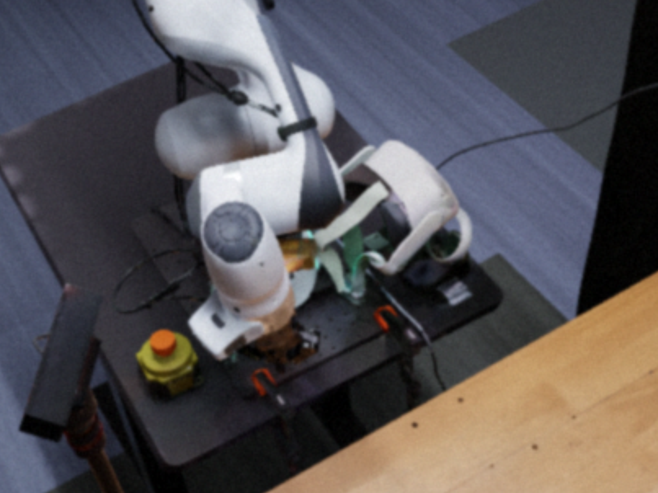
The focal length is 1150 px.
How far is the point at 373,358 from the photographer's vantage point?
1.799 m

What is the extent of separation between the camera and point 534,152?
3.325 meters

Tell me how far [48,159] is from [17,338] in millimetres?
950

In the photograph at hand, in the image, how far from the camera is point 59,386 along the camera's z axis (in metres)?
1.158

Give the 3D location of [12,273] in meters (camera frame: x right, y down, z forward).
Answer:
(-0.881, 0.075, 3.161)

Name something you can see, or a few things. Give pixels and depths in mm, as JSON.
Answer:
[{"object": "white rounded casing", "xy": [392, 173], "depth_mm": 1767}, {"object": "emergency stop button", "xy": [173, 369], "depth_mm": 1736}]

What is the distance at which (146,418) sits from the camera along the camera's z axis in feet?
5.749

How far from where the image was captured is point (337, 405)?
2.593m

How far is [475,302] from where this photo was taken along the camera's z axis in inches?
73.22

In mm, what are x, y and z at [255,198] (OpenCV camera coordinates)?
(-85, -56, 1328)

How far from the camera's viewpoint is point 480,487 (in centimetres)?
161.0

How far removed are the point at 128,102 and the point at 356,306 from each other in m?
0.733

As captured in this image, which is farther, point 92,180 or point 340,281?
point 92,180

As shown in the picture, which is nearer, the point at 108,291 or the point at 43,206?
the point at 108,291

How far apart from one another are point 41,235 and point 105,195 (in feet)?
0.465

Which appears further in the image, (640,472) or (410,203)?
(410,203)

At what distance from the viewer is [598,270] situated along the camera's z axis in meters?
2.295

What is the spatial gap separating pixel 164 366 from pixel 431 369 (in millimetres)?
1202
